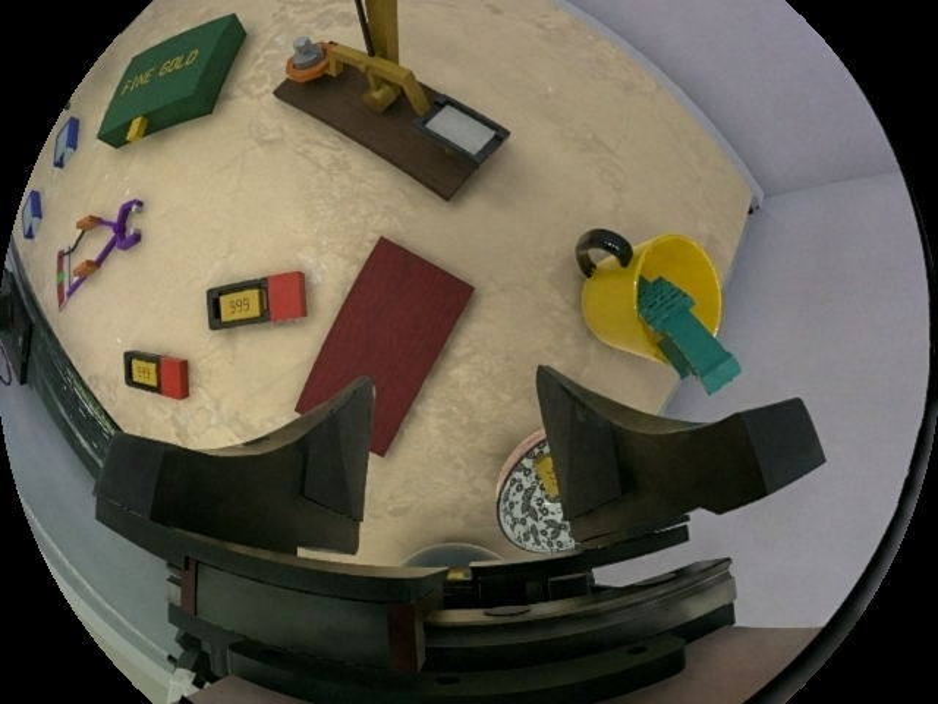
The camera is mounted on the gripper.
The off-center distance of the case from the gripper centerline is 239 mm to the left.
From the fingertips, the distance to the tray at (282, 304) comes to 166 mm.
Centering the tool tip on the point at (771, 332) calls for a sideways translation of 331 mm to the right.
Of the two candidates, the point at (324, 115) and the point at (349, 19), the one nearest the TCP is the point at (324, 115).
